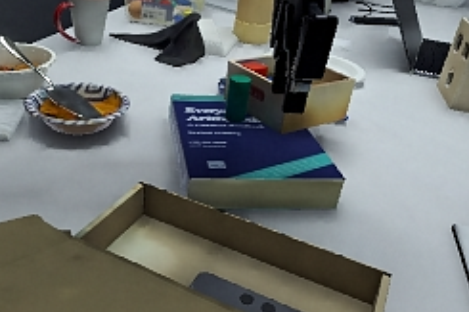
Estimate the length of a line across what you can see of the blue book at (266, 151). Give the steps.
Actual span ≈ 19.1 cm
Edges: (174, 151), (323, 151)
Span in pixels = 323 − 174 = 149 px
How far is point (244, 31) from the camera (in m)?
1.10
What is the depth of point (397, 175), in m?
0.62
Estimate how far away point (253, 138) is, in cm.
58.9
